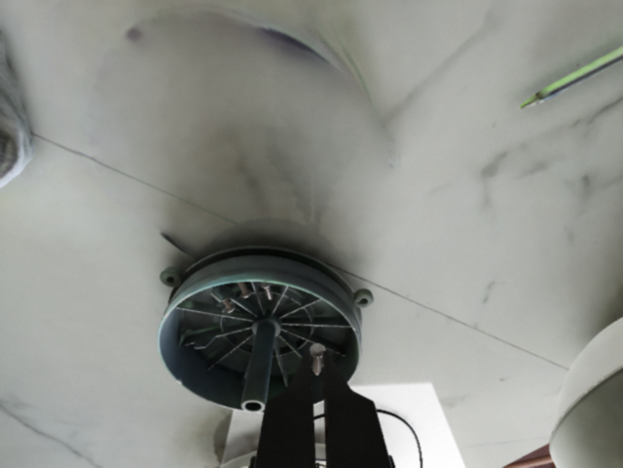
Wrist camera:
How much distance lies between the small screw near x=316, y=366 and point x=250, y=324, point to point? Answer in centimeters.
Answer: Approx. 7 cm.
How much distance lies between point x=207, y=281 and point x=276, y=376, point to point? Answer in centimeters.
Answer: Approx. 10 cm.
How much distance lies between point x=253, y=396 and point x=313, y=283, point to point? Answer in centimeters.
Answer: Approx. 6 cm.
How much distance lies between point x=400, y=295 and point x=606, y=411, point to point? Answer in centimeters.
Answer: Approx. 10 cm.
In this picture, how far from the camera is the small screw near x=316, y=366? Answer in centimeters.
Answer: Approx. 11 cm.
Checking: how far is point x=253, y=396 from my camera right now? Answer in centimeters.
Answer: Approx. 12 cm.
